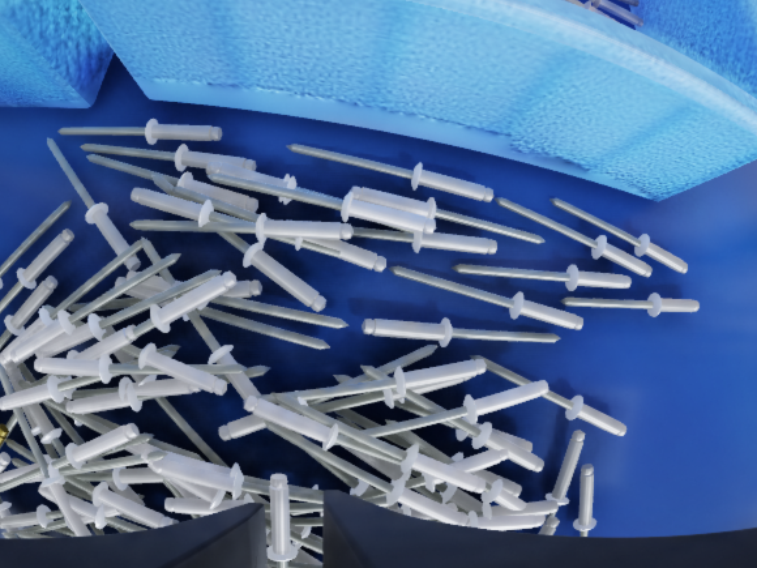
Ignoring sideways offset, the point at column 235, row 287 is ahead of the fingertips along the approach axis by 17 mm.
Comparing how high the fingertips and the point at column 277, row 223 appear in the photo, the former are lower.
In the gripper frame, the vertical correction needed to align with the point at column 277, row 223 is 54 mm up.
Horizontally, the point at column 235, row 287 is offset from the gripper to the left.
